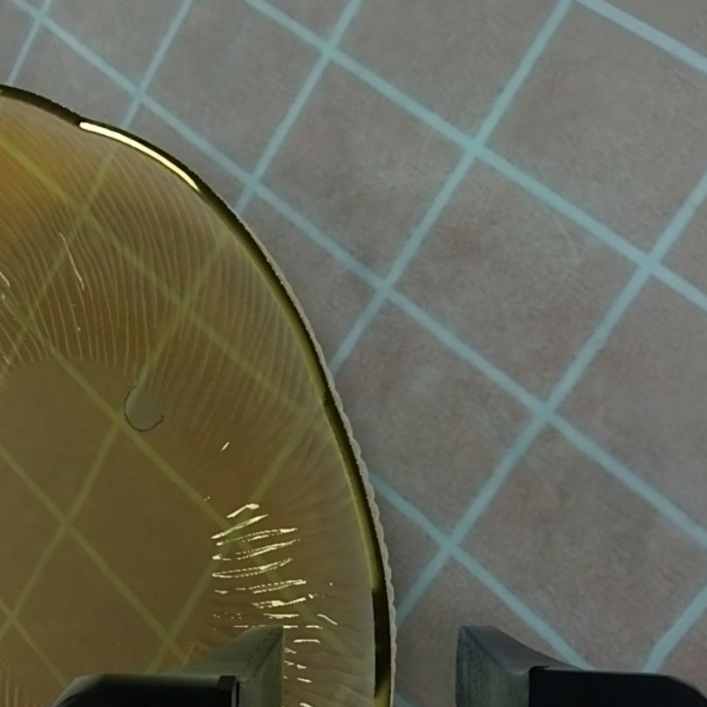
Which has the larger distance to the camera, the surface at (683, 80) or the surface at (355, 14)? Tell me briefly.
The surface at (355, 14) lies farther out.
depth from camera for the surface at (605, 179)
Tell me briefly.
Roughly 19.9 centimetres.
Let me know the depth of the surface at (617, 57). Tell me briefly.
19.6 centimetres or so.
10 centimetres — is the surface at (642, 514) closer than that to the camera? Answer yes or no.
no
